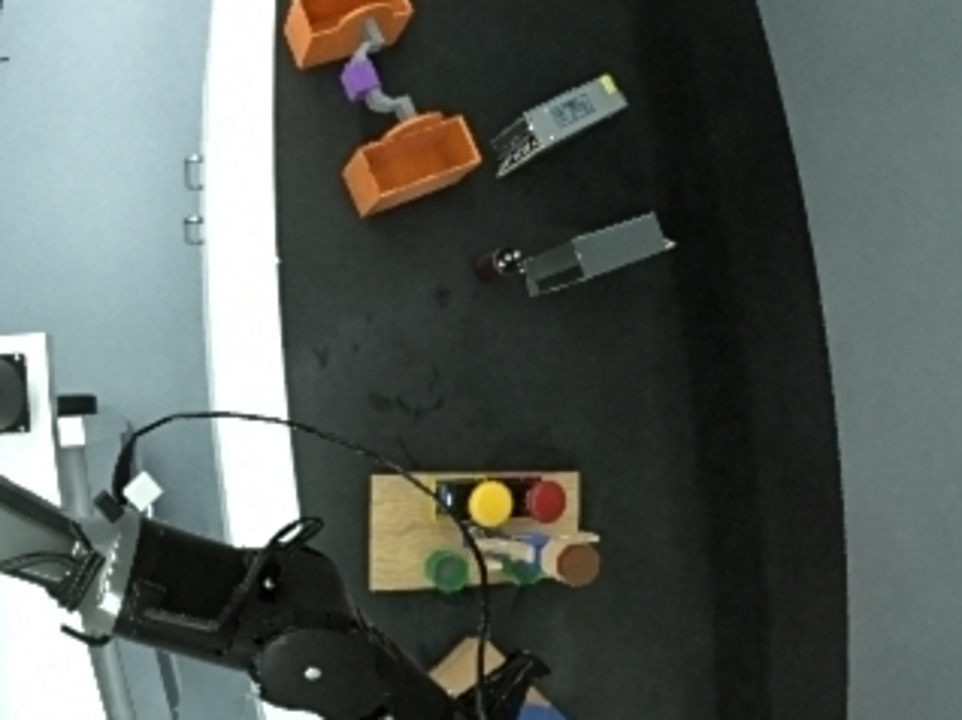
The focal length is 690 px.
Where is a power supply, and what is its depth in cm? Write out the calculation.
Pixel: (570, 122)
Edge pixels: (496, 154), (616, 89)
Span in pixels = √((616 − 496)² + (154 − 89)²) = 136 px
True span ≈ 14.4 cm
Distance from the camera = focal length × true span ÷ span in pixels = 690 × 14.4 ÷ 136 = 73.1 cm
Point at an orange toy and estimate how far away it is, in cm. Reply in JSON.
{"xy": [325, 16], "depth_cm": 66.5}
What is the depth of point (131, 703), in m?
0.573
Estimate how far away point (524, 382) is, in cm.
70.0
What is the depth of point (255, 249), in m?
0.602
